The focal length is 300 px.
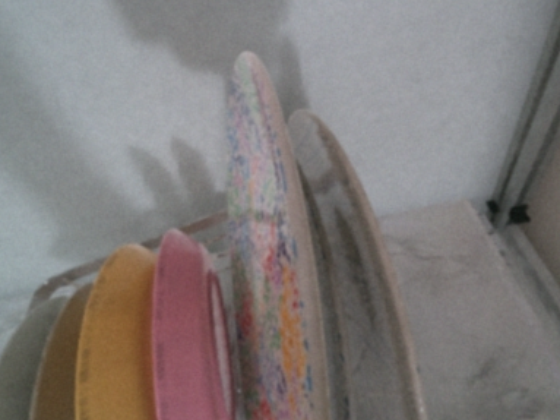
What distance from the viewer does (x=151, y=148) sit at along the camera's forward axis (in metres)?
0.302

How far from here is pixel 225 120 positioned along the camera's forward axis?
278 mm

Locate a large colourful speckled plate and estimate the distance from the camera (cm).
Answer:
(285,353), 13.0 cm

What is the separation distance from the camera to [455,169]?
0.330m

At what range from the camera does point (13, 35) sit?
22.3 cm

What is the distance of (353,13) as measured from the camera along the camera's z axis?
0.208 meters

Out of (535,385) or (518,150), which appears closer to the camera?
(535,385)

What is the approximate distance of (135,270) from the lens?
0.221 meters

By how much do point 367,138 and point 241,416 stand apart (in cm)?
30.7

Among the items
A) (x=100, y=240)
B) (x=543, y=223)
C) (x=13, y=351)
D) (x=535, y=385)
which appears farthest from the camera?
(x=100, y=240)

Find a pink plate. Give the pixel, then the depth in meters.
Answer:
(189, 346), 0.173 meters

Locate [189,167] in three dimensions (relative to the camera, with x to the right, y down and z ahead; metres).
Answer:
(-0.092, -0.047, 0.322)

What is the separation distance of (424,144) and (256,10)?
0.207 metres

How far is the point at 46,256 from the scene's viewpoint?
44.7 centimetres

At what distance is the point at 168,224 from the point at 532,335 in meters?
0.414

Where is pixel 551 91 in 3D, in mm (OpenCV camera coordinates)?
(227, -100, 224)

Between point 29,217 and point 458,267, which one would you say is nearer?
point 458,267

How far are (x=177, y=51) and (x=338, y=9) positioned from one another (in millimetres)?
124

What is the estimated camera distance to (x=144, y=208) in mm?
372
